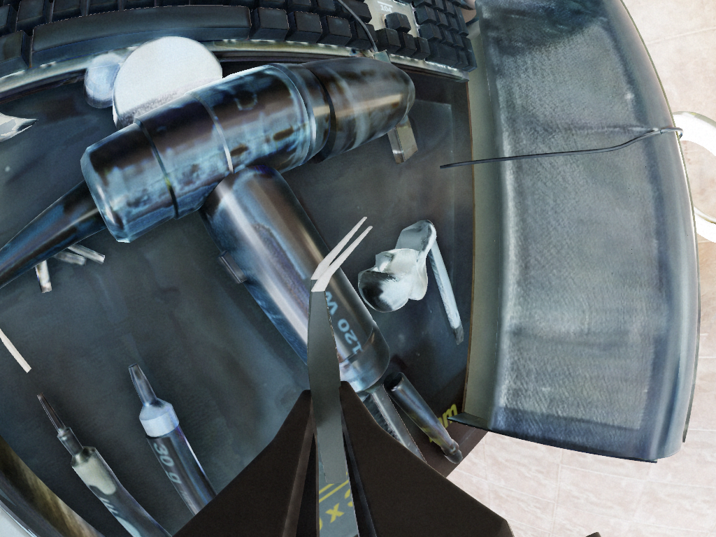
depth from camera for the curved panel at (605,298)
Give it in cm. 17.1
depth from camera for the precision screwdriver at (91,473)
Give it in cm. 9.5
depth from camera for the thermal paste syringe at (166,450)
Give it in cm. 11.7
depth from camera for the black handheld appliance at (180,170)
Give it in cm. 10.5
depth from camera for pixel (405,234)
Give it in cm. 23.0
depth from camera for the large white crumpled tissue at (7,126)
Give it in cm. 8.5
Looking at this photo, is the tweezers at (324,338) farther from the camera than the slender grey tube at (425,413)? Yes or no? No
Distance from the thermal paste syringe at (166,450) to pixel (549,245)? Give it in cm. 25.4
